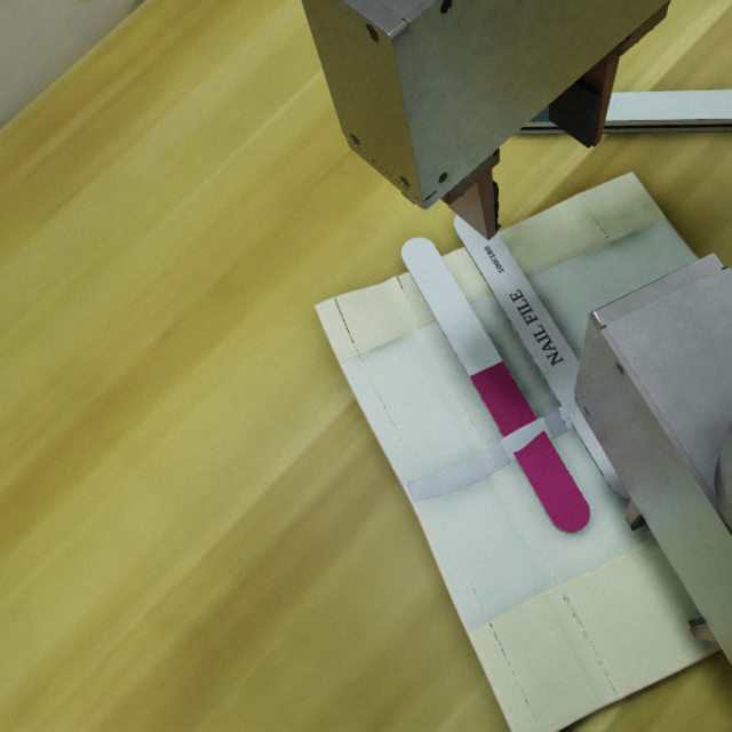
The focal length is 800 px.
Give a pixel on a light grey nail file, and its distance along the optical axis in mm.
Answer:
(522, 316), 415 mm

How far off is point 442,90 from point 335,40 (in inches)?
1.36

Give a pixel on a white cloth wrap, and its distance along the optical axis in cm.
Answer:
[627,575], 36.3 cm

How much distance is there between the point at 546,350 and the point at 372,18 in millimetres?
233

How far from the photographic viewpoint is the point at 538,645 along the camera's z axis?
354mm

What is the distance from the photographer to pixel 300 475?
41.6cm

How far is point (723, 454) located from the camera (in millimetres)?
199

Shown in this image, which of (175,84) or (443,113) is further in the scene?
(175,84)

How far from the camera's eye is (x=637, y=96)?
44.5 centimetres

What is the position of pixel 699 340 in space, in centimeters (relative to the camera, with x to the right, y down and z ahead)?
(9.8, -0.8, 23.5)

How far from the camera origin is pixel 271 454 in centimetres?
42.3

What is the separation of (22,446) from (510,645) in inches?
11.34

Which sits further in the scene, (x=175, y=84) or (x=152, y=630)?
(x=175, y=84)

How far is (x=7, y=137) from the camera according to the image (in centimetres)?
53.8

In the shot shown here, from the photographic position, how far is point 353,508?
40.4cm

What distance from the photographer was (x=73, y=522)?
429 millimetres

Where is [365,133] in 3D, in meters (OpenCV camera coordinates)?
(0.000, -0.079, 0.271)

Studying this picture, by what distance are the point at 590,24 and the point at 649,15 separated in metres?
0.04

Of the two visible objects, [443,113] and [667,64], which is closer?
[443,113]
